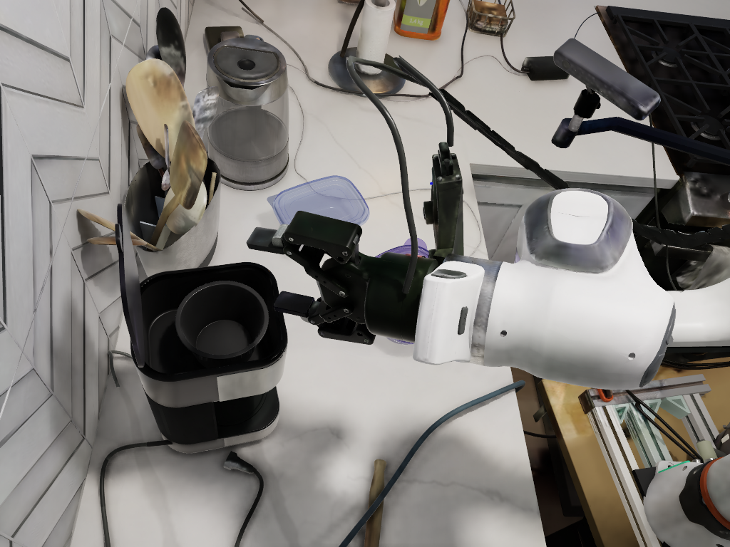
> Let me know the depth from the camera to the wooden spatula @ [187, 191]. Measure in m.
The wooden spatula @ [187, 191] sits about 0.786 meters away.
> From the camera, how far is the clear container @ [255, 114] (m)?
I'd estimate 0.958 meters.
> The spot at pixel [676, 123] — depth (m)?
Approximately 1.391 meters.
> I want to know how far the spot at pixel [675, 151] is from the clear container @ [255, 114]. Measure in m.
Estimated: 1.012 meters.
